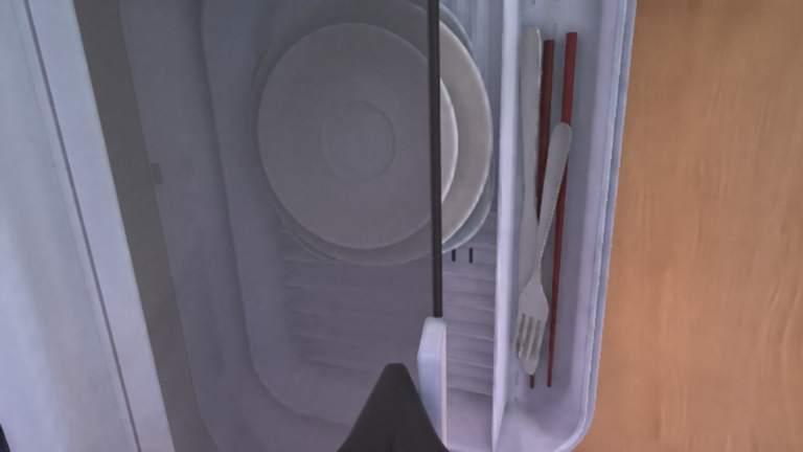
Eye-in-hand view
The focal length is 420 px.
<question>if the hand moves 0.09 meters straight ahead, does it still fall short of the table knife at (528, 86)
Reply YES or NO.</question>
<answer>YES.</answer>
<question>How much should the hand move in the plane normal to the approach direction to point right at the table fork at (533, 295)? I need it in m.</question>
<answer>right: 0.097, down: 0.089</answer>
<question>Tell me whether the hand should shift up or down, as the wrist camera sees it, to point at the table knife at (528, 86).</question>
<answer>up</answer>
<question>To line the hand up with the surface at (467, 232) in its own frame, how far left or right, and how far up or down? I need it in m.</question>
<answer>right: 0.048, down: 0.041</answer>
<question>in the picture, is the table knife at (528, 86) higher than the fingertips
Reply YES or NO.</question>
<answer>YES.</answer>
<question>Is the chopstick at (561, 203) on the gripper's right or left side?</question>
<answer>right</answer>
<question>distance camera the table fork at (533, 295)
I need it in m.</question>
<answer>0.297</answer>
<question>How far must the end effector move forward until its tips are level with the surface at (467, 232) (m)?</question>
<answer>0.175</answer>
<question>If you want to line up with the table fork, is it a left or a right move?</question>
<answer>right</answer>
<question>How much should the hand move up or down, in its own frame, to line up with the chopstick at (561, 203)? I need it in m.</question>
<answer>down: 0.022</answer>
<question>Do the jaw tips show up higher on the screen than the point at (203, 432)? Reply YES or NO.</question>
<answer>YES.</answer>
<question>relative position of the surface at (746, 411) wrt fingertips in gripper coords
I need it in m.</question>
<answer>right: 0.262, down: 0.177, forward: 0.147</answer>
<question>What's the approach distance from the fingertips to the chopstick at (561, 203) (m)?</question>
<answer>0.180</answer>
